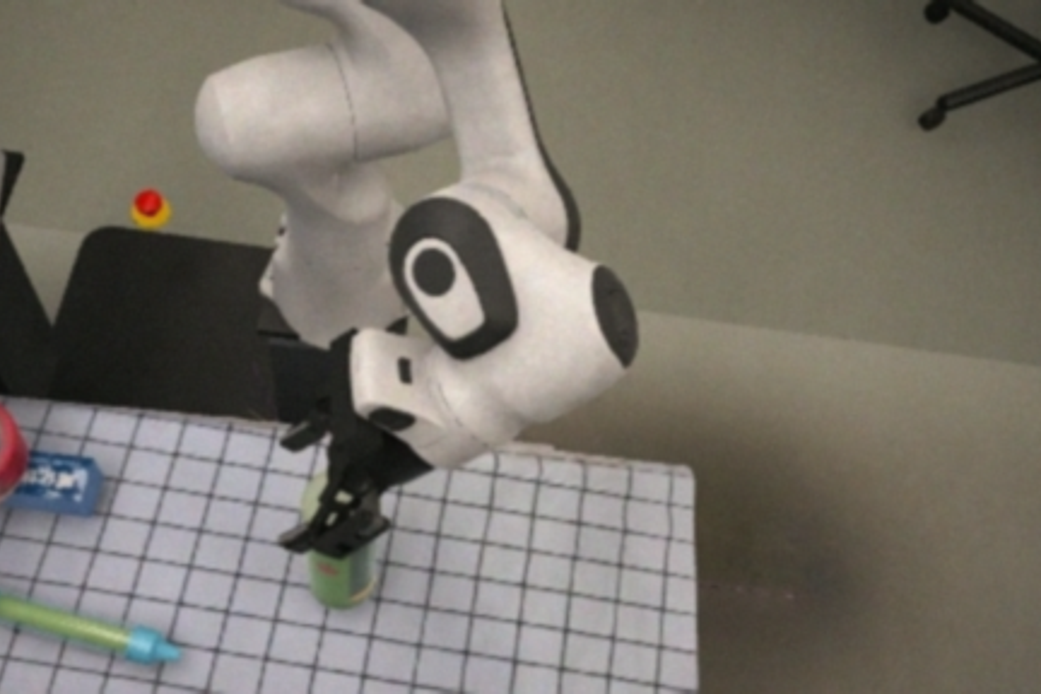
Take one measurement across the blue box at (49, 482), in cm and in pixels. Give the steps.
Physical size ~ 6.0 cm
Endpoints: (46, 510), (54, 453)
Apparent size = sqrt((54 - 46)**2 + (510 - 453)**2) = 58 px
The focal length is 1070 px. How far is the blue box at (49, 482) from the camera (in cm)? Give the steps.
Distance from the camera = focal length * physical size / apparent size = 1070 * 6.0 / 58 = 110.7 cm
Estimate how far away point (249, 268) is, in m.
1.939
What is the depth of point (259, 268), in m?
1.941
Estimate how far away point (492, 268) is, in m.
0.698
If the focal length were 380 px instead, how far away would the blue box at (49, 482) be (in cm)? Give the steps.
Distance from the camera = focal length * physical size / apparent size = 380 * 6.0 / 58 = 39.3 cm
